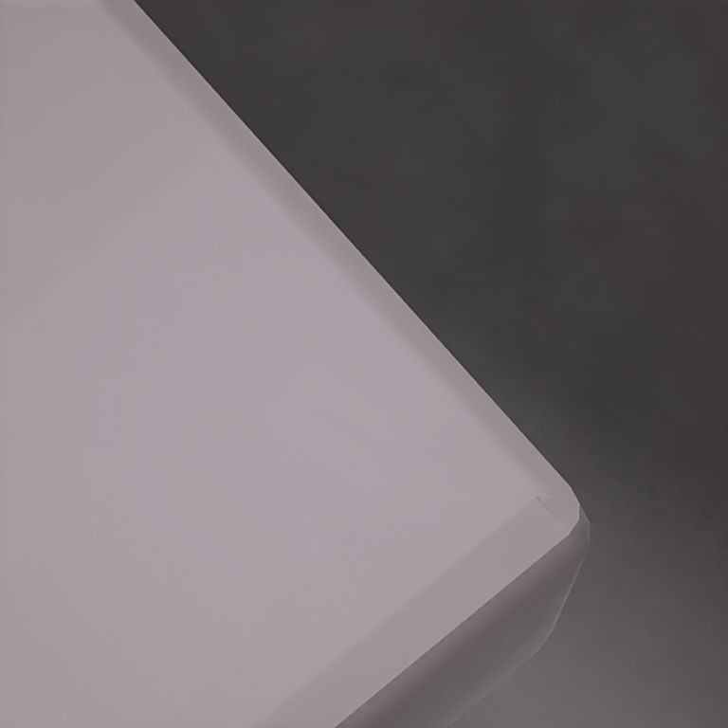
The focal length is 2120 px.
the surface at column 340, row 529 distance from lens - 0.436 m
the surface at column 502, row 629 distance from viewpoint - 0.444 m
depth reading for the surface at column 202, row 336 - 0.457 m
